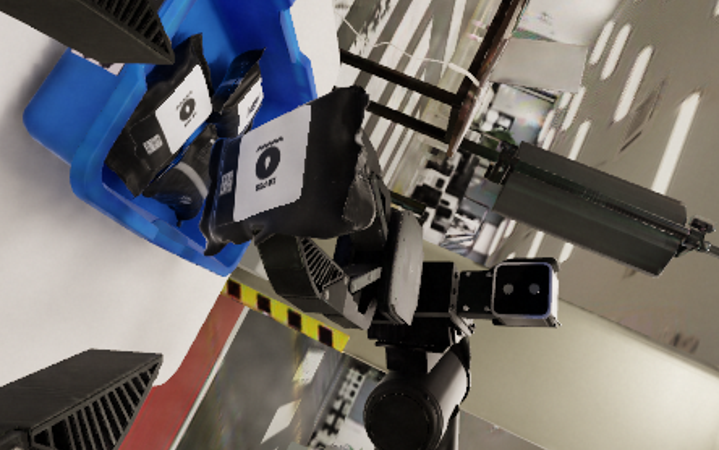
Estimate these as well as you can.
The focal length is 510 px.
distance from camera to the black packet near (x=319, y=143)? 253 millimetres
Tell me the distance from the viewpoint to the table near (x=463, y=99). 1426 millimetres
Distance between the spot at pixel (x=131, y=403) and the table near (x=463, y=99) please 1387 millimetres
